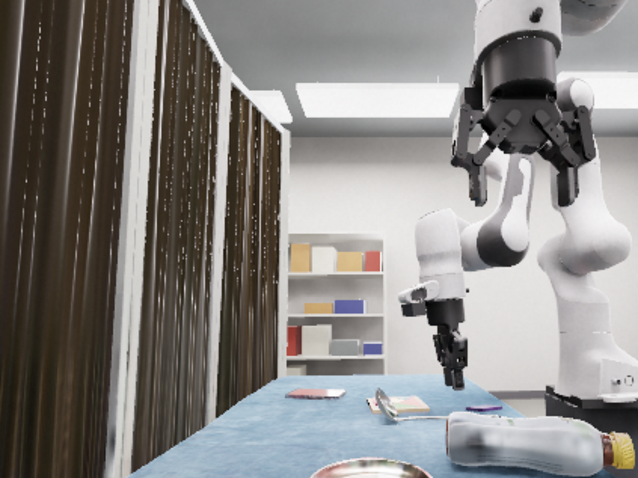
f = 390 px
Range to the surface at column 512, row 468? Answer in a sentence.
=> The camera is separated from the surface at column 512, row 468 by 415 mm.
how about the white bottle at column 557, row 453, is it farther than 200 mm from the camera
=> Yes
Which one is more in the foreground, the surface at column 545, row 254 or the surface at column 623, row 428? Answer in a sentence.
=> The nearer to the camera, of the surface at column 545, row 254 and the surface at column 623, row 428, is the surface at column 623, row 428.
The surface at column 590, row 198 vs the surface at column 370, row 432, which is nearer the lens? Answer in a sentence.
=> Between the surface at column 590, row 198 and the surface at column 370, row 432, the one closer to the camera is the surface at column 370, row 432.
I want to know how far the surface at column 590, row 198 is from the white bottle at column 557, row 453. Answer in a sentence.
=> The distance from the surface at column 590, row 198 to the white bottle at column 557, row 453 is 632 mm.
